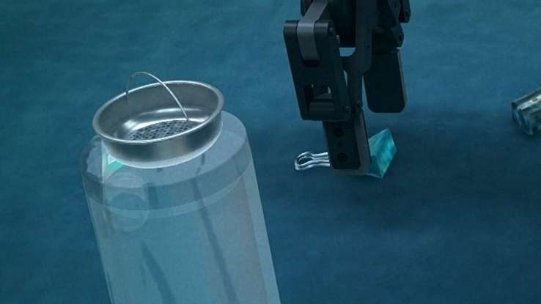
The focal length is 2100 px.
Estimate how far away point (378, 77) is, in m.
1.20
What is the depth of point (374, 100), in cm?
120.5
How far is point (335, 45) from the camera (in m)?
1.08
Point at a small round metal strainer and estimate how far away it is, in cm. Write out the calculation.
Location: (155, 134)
Edge pixels: (96, 111), (219, 133)
Span in the image = sqrt((219 - 96)^2 + (133 - 111)^2) = 125 px
True span ≈ 5.1 cm
Distance = focal length * true span / span in the image = 2100 * 5.1 / 125 = 85.7 cm
